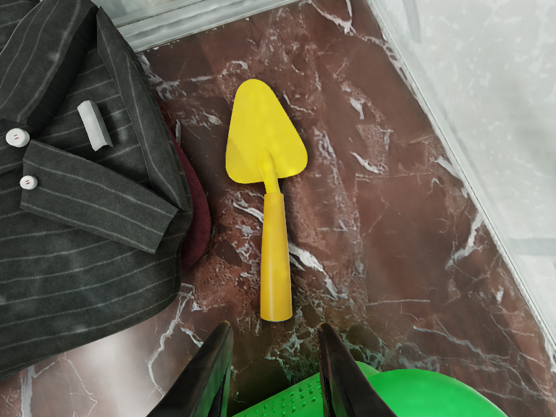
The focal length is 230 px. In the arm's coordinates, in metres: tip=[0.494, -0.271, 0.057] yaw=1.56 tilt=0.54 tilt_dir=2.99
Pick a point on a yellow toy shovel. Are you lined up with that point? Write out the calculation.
Yellow toy shovel: pixel (276, 153)
Going straight down, the gripper lands at: (266, 289)
Gap right in the picture: about 0.011 m
Gap up in the picture: about 0.114 m
Picture right, in the arm's axes = (cos(yaw), sin(yaw)) = (cos(1.56), sin(1.56)) = (0.011, 1.000)
Picture up, in the arm's axes = (-sin(yaw), cos(yaw)) = (-1.000, 0.011)
Move = gap right * picture right + gap up * picture up = 0.011 * (0.011, 1.000) + 0.114 * (-1.000, 0.011) = (-0.114, 0.012) m
Goal = tip + move = (0.494, -0.271) + (-0.114, 0.012) = (0.380, -0.259) m
Length of the move = sqrt((-0.114)^2 + 0.012^2) = 0.115 m
Lined up (within 0.02 m)? 0.115 >= 0.02, so no
